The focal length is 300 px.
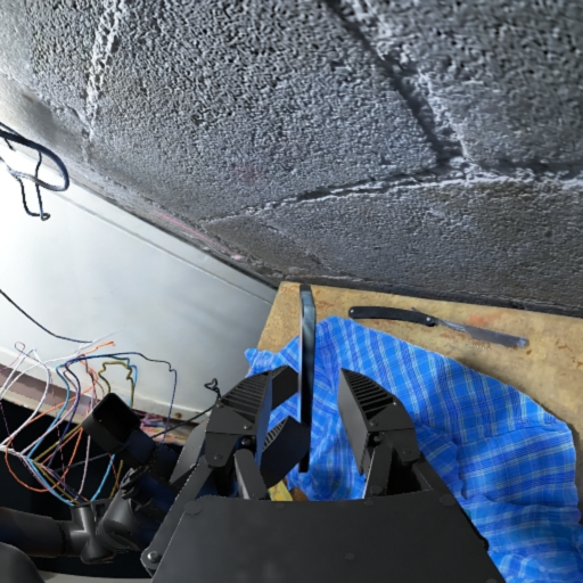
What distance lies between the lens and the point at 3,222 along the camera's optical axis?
40.1cm

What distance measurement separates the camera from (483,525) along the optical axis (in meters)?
0.189

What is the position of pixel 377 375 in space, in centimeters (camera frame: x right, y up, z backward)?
(11.2, -10.9, -37.4)

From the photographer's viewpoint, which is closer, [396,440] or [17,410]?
[396,440]

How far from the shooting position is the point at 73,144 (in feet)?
0.944

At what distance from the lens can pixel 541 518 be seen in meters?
0.150

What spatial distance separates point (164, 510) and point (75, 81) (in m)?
0.429

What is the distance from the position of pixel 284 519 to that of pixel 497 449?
29.7cm

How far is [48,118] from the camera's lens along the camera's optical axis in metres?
0.233

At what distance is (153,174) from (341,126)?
256 millimetres

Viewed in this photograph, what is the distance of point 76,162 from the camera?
35.4 cm

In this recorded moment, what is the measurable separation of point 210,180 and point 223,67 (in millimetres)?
167

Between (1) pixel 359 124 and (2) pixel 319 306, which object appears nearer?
(1) pixel 359 124

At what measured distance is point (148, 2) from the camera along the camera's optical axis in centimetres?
8.9

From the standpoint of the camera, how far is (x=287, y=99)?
0.490ft

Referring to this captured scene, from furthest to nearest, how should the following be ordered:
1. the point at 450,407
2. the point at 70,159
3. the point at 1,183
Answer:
the point at 1,183
the point at 70,159
the point at 450,407

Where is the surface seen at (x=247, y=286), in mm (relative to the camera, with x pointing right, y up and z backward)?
(-111, 13, -765)
